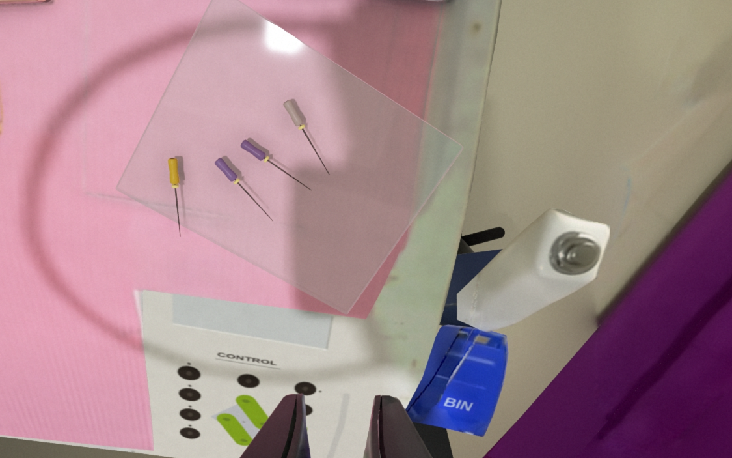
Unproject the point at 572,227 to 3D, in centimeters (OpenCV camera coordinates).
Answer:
(9.0, -0.1, 24.3)

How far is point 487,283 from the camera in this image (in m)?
0.30

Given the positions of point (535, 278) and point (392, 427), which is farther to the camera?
point (535, 278)

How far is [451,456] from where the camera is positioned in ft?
1.56

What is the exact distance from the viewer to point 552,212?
0.804 ft

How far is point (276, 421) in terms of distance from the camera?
83 millimetres

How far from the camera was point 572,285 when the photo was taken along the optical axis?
26.0 centimetres

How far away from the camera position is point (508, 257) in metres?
0.27

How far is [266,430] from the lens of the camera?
0.08 meters

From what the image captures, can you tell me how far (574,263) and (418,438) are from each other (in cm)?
19.0

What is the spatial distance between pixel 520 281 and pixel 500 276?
1.2cm

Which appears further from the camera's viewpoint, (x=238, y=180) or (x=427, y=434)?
(x=427, y=434)

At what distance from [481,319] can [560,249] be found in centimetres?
10.3

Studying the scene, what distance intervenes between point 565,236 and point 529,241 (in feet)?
0.05

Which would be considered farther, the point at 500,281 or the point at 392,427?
the point at 500,281

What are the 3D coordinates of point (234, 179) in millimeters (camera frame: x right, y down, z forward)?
(-53, -20, 227)

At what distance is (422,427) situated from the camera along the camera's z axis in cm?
50.6
